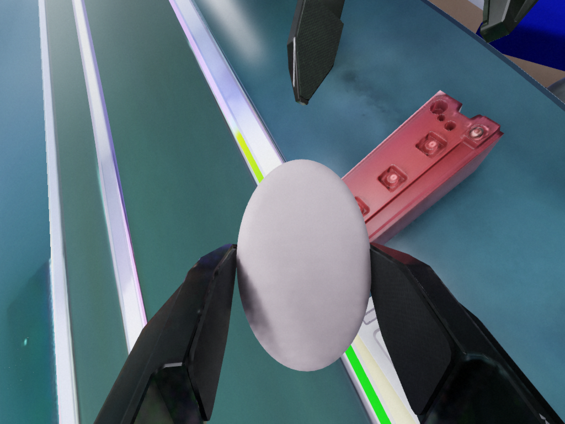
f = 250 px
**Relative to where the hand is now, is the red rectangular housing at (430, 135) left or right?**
right

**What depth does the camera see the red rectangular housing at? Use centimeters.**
18.9

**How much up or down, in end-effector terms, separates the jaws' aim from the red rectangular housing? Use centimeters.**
up 2.0

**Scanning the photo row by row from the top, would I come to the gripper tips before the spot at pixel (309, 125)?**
no

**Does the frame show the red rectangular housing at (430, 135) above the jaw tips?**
yes

